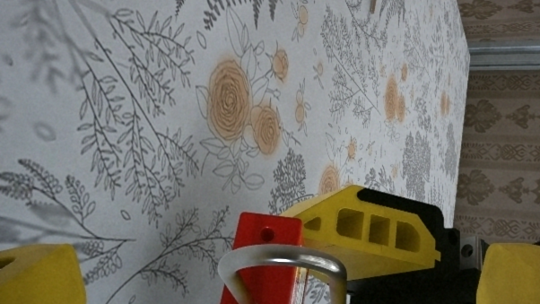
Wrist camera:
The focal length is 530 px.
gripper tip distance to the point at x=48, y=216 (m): 0.111
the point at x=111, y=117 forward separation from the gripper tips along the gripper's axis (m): 0.107
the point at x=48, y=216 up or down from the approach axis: down
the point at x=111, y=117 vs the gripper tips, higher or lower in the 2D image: higher
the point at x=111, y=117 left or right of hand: left
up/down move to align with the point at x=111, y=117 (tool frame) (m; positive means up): -0.023
